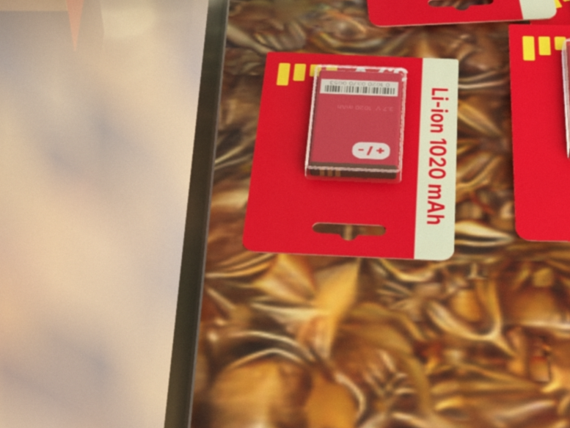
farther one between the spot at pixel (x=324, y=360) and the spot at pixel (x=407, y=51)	spot at pixel (x=407, y=51)
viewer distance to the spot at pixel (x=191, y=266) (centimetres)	62.9
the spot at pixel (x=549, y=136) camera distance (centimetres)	67.3
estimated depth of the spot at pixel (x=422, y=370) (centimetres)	60.6
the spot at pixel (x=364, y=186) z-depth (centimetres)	66.5
